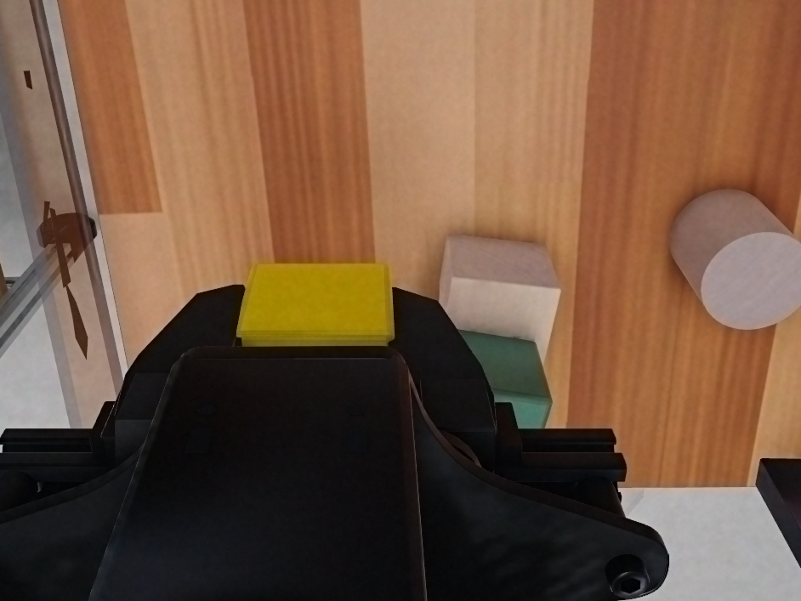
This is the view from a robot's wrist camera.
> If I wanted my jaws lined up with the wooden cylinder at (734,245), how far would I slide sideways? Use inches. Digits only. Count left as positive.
-4.0
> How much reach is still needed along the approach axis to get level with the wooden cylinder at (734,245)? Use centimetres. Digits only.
4.4
